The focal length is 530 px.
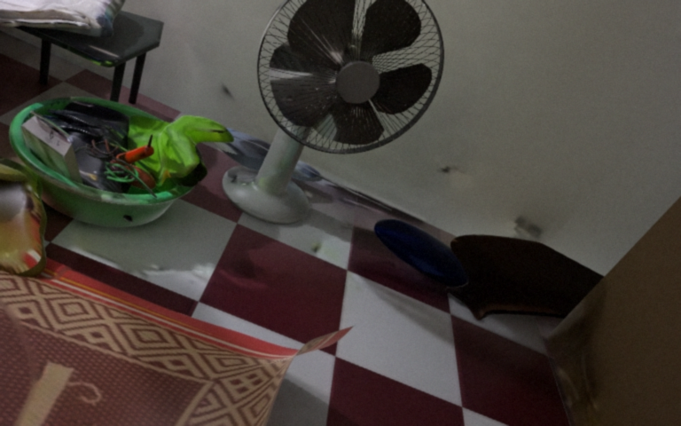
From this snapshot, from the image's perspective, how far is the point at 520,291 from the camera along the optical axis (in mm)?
1617

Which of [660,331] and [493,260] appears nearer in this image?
[660,331]

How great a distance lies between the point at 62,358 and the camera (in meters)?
0.832

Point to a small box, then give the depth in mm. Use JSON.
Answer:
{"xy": [52, 150], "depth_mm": 1011}

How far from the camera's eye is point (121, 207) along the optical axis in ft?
3.617

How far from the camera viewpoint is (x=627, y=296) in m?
1.322

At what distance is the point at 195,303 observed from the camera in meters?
1.091

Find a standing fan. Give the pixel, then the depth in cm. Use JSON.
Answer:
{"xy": [306, 65], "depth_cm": 122.0}

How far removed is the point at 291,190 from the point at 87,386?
0.846 metres

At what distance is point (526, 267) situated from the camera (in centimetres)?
169.7

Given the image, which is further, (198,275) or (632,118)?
(632,118)

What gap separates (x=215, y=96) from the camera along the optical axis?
1.653 metres

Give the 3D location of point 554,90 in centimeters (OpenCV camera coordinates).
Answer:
(62.7, -35.7, 154.6)

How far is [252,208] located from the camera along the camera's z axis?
4.638 feet

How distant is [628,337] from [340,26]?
0.996m

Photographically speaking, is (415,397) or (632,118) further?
(632,118)

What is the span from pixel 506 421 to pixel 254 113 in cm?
112.5

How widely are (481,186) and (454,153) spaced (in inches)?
5.89

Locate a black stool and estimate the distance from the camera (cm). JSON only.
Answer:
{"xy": [142, 29], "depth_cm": 139.2}

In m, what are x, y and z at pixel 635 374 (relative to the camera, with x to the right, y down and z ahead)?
(0.668, 0.367, 1.197)
